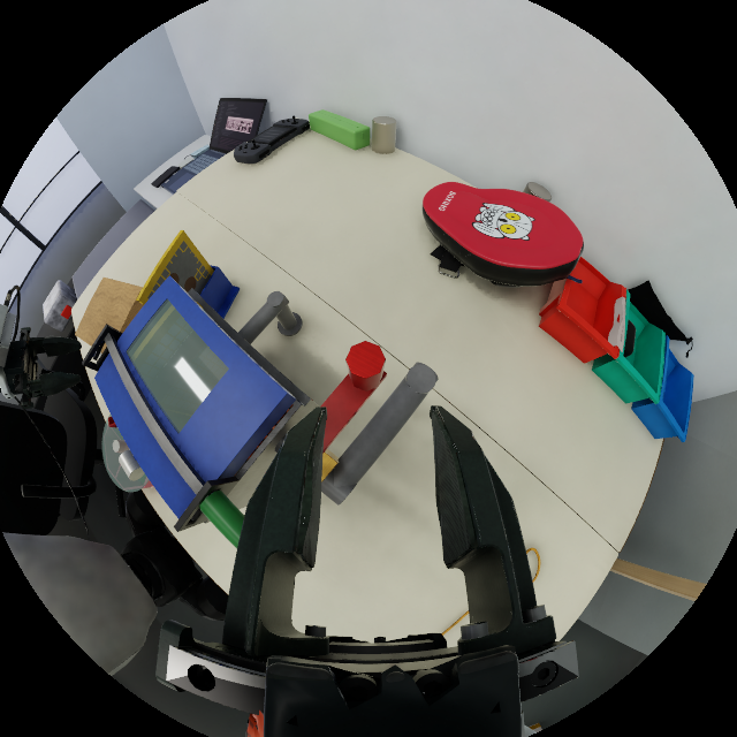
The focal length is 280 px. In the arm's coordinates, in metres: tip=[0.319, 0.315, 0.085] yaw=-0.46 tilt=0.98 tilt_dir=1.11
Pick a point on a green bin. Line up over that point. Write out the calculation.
Green bin: pixel (636, 386)
Where the gripper would land: (373, 426)
Offset right in the image: about 0.405 m
Offset up in the image: about 0.041 m
Image right, in the arm's axes = (cos(yaw), sin(yaw)) = (cos(-0.46), sin(-0.46)) = (0.896, -0.444)
Image up, in the arm's axes = (-sin(yaw), cos(yaw)) = (0.444, 0.896)
Move = offset right * image right + offset up * image up = 0.405 * (0.896, -0.444) + 0.041 * (0.444, 0.896) = (0.381, -0.143) m
Target = tip + move = (0.319, 0.315) + (0.381, -0.143) = (0.700, 0.172) m
Length of the move = sqrt(0.381^2 + (-0.143)^2) = 0.407 m
Lined up before the move (within 0.02 m)? 0.407 >= 0.02, so no
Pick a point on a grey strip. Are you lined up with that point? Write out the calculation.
Grey strip: pixel (154, 420)
Where the gripper would land: (373, 426)
Offset right in the image: about -0.133 m
Offset up in the image: about -0.008 m (as if seen from straight overhead; perspective puts the point's pixel above the landing spot)
Image right, in the arm's axes = (cos(yaw), sin(yaw)) = (cos(-0.46), sin(-0.46)) = (0.896, -0.444)
Image up, in the arm's axes = (-sin(yaw), cos(yaw)) = (0.444, 0.896)
Move = offset right * image right + offset up * image up = -0.133 * (0.896, -0.444) + (-0.008) * (0.444, 0.896) = (-0.123, 0.052) m
Target = tip + move = (0.319, 0.315) + (-0.123, 0.052) = (0.196, 0.367) m
Length of the move = sqrt((-0.123)^2 + 0.052^2) = 0.134 m
Lined up (within 0.02 m)? 0.134 >= 0.02, so no
